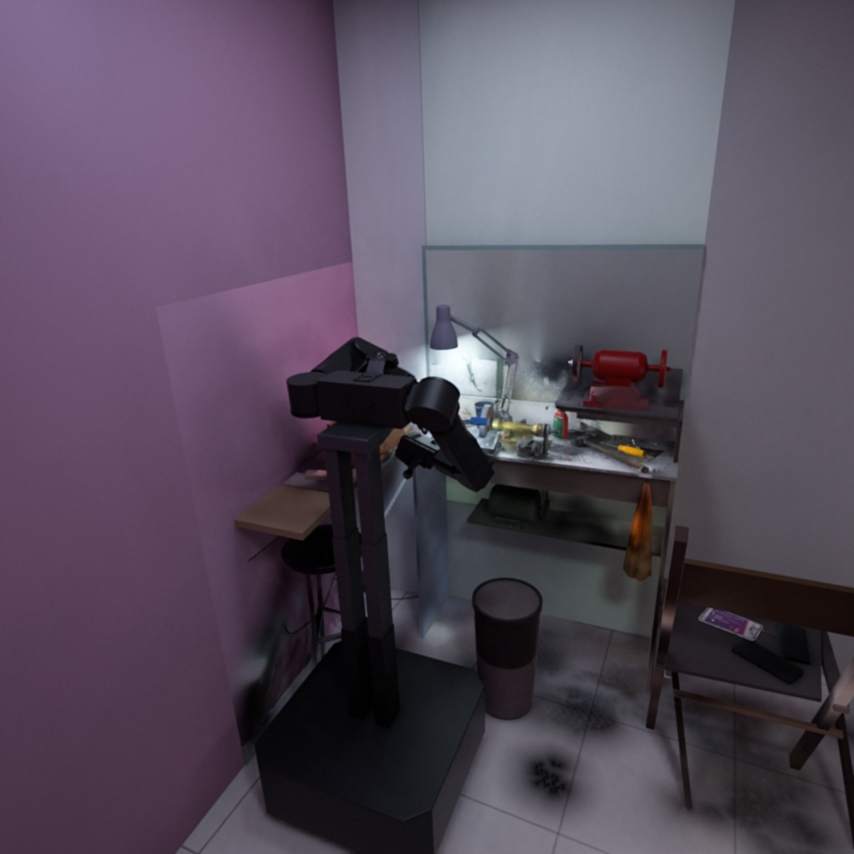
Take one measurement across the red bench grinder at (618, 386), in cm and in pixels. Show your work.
Real span ≈ 20.4 cm
Edge pixels: (617, 408), (620, 350)
Span in pixels = sqrt((620 - 617)^2 + (408 - 350)^2) = 58 px
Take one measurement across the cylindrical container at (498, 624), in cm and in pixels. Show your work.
Real span ≈ 51.9 cm
Edge pixels: (496, 718), (509, 577)
Span in pixels = sqrt((509 - 496)^2 + (718 - 577)^2) = 142 px
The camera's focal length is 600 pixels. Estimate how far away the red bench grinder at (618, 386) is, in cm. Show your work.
Distance = focal length * real span / span in pixels = 600 * 20.4 / 58 = 211.0 cm
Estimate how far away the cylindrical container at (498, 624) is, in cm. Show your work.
Distance = focal length * real span / span in pixels = 600 * 51.9 / 142 = 219.3 cm
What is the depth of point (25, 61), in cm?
118.2
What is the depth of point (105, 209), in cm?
137.8
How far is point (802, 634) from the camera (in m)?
1.859
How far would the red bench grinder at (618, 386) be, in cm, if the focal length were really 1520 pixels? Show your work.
Distance = focal length * real span / span in pixels = 1520 * 20.4 / 58 = 534.6 cm
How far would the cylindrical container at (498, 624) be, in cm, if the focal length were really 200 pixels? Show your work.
Distance = focal length * real span / span in pixels = 200 * 51.9 / 142 = 73.1 cm
